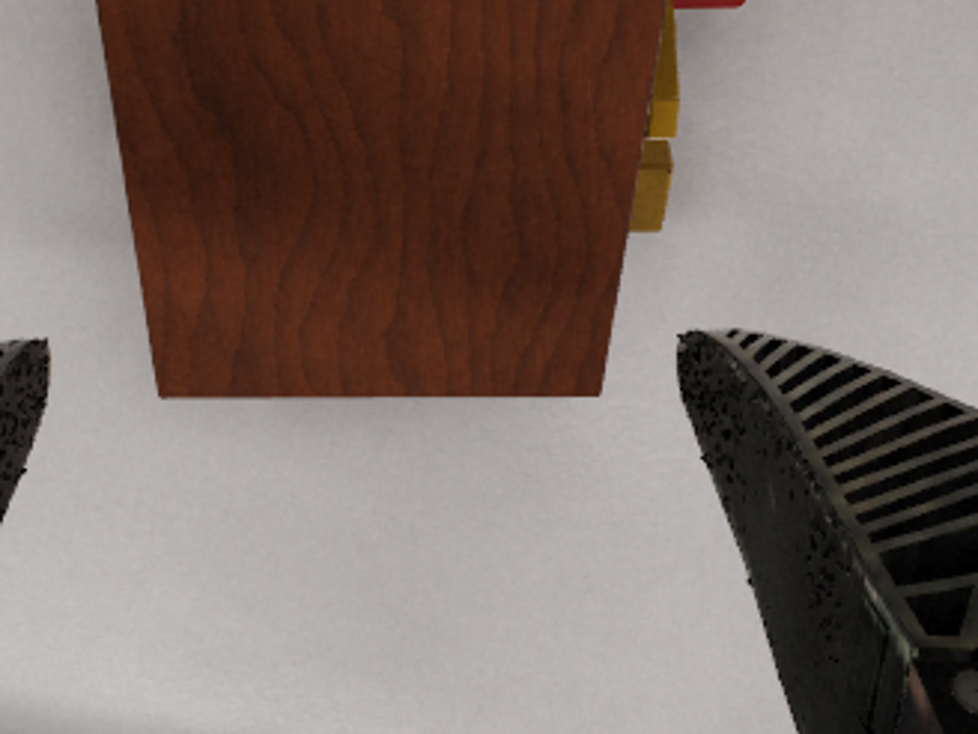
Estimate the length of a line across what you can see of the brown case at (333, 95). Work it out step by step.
Real size: about 6.6 cm
Edge pixels: (110, 97), (679, 92)
Size in the image = sqrt((679 - 110)^2 + (97 - 92)^2) = 569 px
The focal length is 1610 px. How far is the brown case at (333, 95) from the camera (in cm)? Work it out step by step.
Depth = focal length * real size / size in the image = 1610 * 6.6 / 569 = 18.7 cm
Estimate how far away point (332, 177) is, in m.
0.193
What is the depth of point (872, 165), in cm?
23.2
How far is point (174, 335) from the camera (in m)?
0.215
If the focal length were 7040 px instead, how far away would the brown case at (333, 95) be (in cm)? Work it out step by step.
Depth = focal length * real size / size in the image = 7040 * 6.6 / 569 = 81.7 cm
